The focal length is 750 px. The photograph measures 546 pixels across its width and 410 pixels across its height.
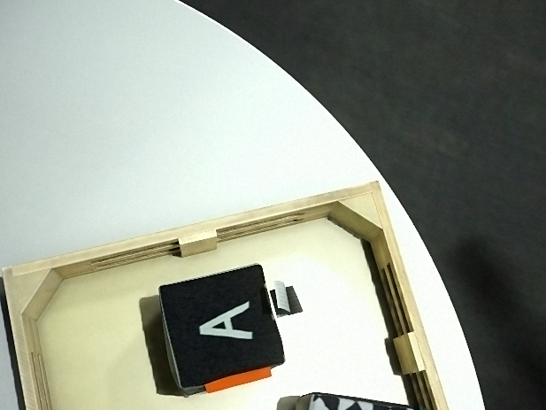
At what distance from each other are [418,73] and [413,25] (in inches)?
4.21

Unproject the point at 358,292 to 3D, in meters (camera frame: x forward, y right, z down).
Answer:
(0.628, 0.072, 0.074)

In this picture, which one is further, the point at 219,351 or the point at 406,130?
the point at 406,130

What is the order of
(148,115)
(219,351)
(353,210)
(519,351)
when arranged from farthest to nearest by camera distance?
1. (519,351)
2. (148,115)
3. (353,210)
4. (219,351)

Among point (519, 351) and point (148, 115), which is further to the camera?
point (519, 351)

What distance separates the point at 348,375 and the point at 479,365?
83.4cm

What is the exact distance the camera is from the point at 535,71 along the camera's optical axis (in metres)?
1.535

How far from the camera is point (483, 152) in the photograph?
1478mm

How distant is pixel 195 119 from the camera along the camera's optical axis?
66.4 cm

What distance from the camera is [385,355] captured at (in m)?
0.616

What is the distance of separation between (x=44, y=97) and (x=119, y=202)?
4.63 inches

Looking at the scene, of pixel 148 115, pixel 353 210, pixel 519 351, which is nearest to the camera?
pixel 353 210

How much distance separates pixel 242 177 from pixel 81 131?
146mm

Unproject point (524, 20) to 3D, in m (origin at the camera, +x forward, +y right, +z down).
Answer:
(1.565, 0.525, -0.384)

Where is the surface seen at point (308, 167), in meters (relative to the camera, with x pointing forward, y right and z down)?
(0.660, 0.031, -0.033)

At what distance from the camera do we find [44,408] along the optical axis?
55.9 cm

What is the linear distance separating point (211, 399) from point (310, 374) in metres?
0.082

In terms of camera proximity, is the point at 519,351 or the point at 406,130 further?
the point at 406,130

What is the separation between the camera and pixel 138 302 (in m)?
0.613

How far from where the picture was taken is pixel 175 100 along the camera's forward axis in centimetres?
66.7

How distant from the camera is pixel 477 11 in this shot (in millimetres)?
1561

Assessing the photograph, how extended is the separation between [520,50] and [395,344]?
1104mm

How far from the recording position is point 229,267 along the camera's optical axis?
0.626m
